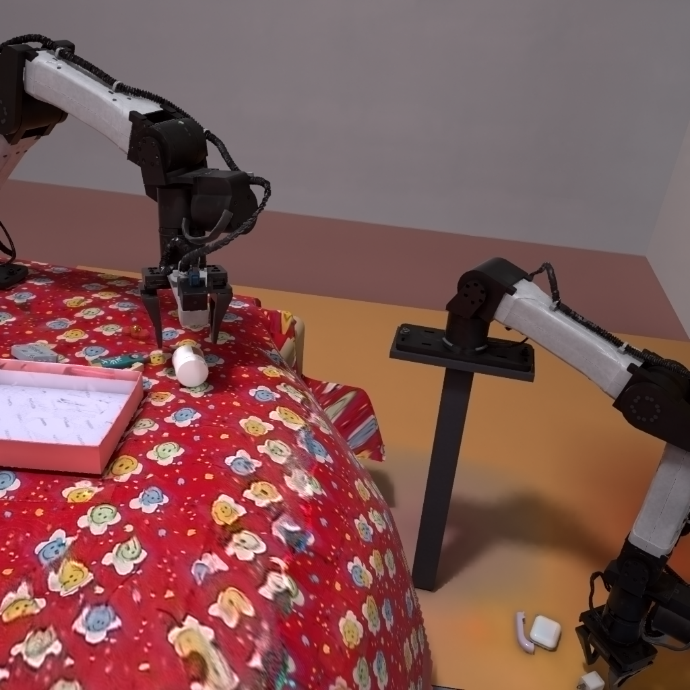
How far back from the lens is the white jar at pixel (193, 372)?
About 99.3 centimeters.
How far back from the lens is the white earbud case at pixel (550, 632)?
About 128.3 centimeters.
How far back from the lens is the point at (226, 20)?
About 242.0 centimeters.
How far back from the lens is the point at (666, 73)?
About 236.9 centimeters.
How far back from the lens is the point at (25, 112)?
About 99.5 centimeters.
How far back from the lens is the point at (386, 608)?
About 85.5 centimeters.
